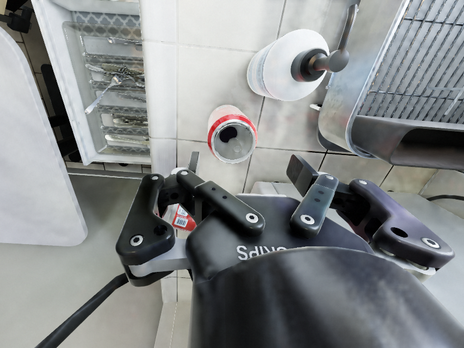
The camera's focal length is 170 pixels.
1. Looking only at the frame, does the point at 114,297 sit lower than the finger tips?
Yes
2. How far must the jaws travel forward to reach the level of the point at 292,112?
About 167 mm
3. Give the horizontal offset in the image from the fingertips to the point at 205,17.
Left: 41 mm
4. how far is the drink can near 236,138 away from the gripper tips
About 46 mm
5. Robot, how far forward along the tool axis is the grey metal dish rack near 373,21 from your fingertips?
About 83 mm
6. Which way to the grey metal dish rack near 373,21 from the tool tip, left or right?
Right
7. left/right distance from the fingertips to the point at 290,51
Right: 45 mm
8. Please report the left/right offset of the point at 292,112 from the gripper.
Right: 115 mm
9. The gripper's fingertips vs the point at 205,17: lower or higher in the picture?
Lower
